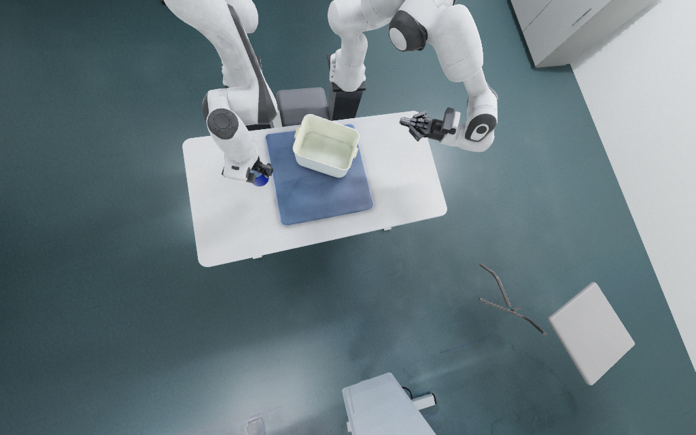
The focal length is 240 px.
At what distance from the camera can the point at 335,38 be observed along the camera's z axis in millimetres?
2162

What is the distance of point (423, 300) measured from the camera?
1.850 meters

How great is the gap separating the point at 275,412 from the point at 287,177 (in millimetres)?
1555

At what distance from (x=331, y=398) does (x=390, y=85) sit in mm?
2538

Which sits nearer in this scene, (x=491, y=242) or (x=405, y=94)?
(x=491, y=242)

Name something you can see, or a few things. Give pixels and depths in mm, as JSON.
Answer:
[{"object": "white box", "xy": [331, 155], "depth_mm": 1112}]

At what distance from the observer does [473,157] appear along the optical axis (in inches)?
84.83

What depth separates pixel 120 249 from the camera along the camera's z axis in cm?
160.1

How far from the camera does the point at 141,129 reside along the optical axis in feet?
5.780

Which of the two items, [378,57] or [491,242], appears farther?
[378,57]

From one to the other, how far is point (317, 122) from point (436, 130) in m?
0.494

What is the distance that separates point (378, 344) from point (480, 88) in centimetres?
166.9

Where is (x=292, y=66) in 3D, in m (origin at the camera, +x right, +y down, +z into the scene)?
(-0.474, -1.288, 2.044)

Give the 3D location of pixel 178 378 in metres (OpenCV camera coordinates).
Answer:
(-1.079, 1.023, 1.521)

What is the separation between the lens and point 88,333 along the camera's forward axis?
1.492m

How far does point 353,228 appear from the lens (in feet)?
3.577

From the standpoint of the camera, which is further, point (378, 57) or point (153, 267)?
point (378, 57)

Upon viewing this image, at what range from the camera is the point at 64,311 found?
4.900 feet
